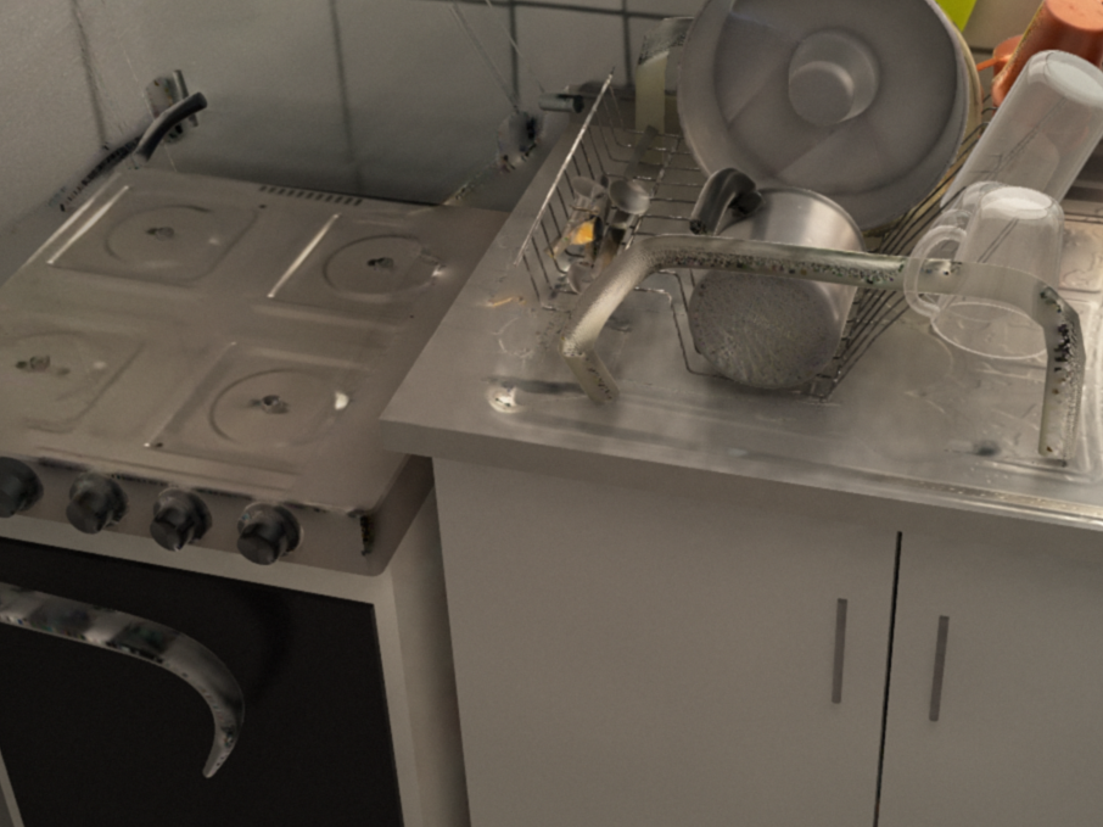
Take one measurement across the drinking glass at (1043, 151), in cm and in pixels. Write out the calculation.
Real size ≈ 7.9 cm
Opposite edges: (991, 119), (1078, 173)
Size in pixels = √((1078 − 991)² + (173 − 119)²) = 102 px
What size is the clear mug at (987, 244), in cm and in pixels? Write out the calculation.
Real size ≈ 11.7 cm
Opposite edges: (968, 350), (998, 186)
Size in pixels = √((998 − 968)² + (350 − 186)²) = 167 px
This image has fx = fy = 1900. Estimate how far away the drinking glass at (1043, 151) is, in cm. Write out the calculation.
Distance from the camera = focal length × real size / size in pixels = 1900 × 7.9 / 102 = 147.2 cm
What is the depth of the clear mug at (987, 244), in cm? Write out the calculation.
Distance from the camera = focal length × real size / size in pixels = 1900 × 11.7 / 167 = 133.1 cm
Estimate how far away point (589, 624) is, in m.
1.603
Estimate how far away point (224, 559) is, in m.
1.671
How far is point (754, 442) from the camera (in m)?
1.456
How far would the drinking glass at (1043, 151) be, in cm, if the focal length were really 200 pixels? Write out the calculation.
Distance from the camera = focal length × real size / size in pixels = 200 × 7.9 / 102 = 15.5 cm
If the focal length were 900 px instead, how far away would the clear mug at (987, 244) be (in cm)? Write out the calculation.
Distance from the camera = focal length × real size / size in pixels = 900 × 11.7 / 167 = 63.1 cm
